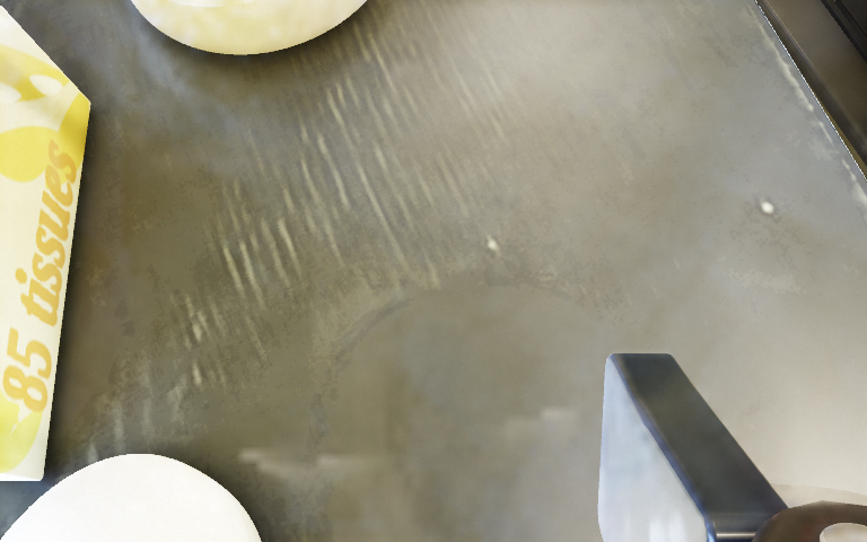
Question: The spot at (621, 26), left of the hand or right of it?
[A] right
[B] left
Answer: [A]

Question: Is the spot at (38, 99) on the left or right of the gripper as seen in the photo?
[A] right
[B] left
Answer: [B]

Question: Robot, is the spot at (474, 331) under 17cm from your finger tips?
[A] Yes
[B] No
Answer: [A]

Question: wrist camera: gripper needs up or down to point at the spot at (38, 99)?
[A] up
[B] down
Answer: [A]

Question: Work out how far the spot at (38, 99) is from the camera's viewpoint.
[A] 12cm
[B] 44cm
[C] 23cm
Answer: [C]

Question: In the camera on the hand, the spot at (621, 26) is how much up or down from the gripper center line?
[A] down 5cm
[B] up 5cm
Answer: [B]

